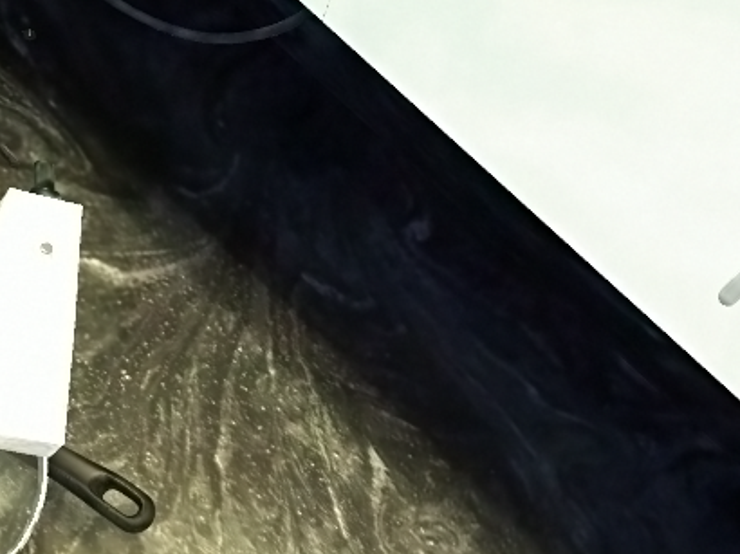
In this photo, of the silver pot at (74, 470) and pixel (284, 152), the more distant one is pixel (284, 152).
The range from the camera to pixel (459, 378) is 4 feet.
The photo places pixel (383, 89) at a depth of 4 feet.
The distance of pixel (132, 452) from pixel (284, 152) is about 1 foot.
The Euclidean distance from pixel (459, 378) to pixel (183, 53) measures 1 foot.
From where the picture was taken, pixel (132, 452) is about 4 feet away.
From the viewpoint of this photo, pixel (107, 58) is 4 feet away.
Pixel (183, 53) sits 4 feet from the camera.
